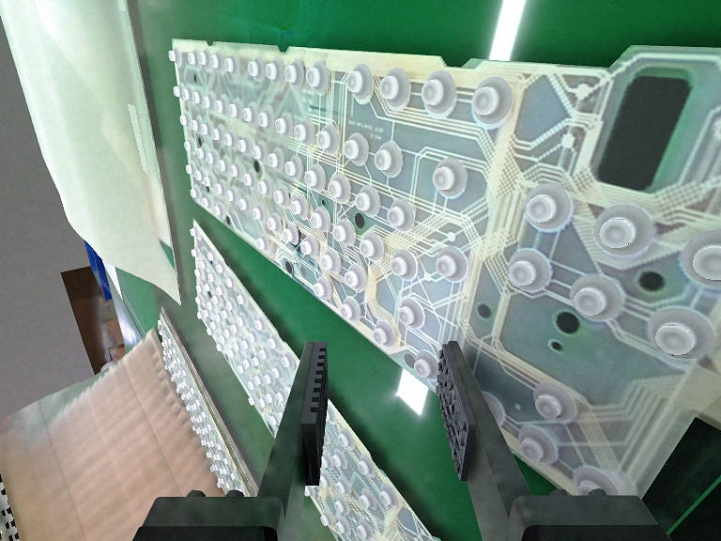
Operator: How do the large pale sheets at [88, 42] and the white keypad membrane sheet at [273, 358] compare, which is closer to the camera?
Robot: white keypad membrane sheet
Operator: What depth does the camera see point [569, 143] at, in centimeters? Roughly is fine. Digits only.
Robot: 10
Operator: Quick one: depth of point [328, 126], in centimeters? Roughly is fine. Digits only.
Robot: 17
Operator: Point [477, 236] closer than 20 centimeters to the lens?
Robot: Yes
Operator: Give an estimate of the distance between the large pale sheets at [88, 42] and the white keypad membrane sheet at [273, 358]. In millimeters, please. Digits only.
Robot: 356
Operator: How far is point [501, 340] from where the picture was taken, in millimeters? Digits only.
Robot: 132
